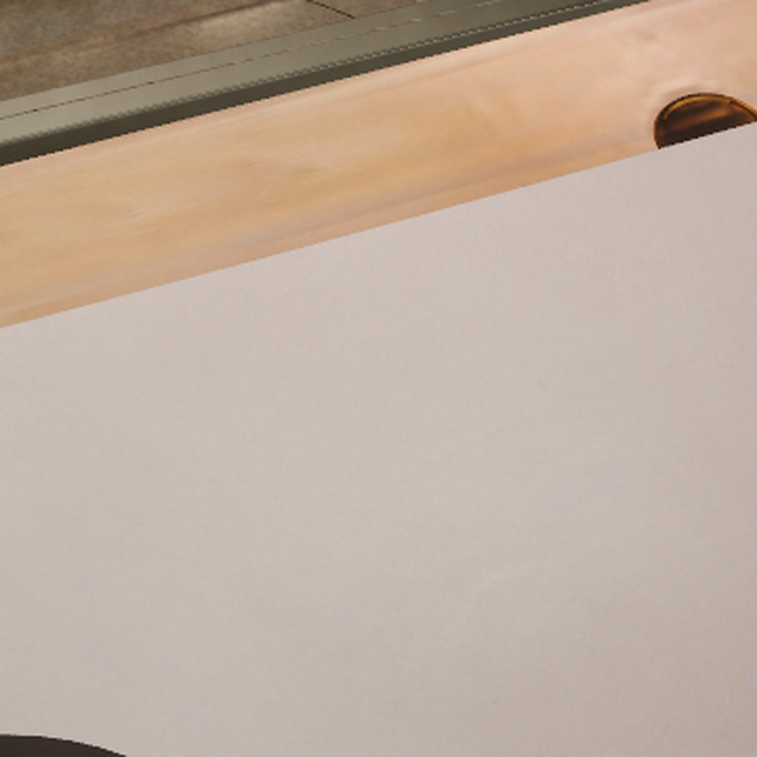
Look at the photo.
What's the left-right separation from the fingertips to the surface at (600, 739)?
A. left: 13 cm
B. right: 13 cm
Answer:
B
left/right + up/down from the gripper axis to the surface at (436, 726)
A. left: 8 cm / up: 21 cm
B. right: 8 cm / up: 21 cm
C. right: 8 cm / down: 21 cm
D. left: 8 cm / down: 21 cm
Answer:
C
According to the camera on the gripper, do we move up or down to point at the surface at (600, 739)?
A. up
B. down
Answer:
B
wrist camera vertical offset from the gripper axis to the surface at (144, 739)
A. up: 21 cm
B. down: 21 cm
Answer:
B
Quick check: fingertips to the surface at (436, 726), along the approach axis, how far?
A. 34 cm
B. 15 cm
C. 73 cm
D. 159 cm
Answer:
A
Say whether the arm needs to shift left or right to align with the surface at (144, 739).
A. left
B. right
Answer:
A
